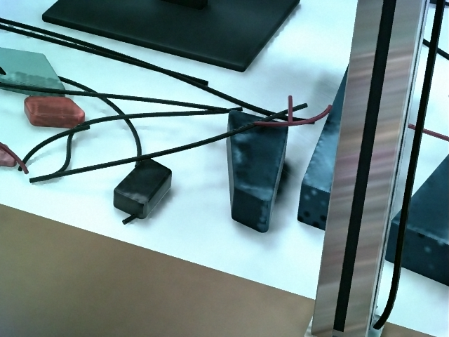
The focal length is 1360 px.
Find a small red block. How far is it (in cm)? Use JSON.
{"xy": [60, 116], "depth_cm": 120.2}
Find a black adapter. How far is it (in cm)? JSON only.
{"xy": [138, 192], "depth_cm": 110.6}
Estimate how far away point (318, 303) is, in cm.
97.0
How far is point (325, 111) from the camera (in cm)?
117.2
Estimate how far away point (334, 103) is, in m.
1.201
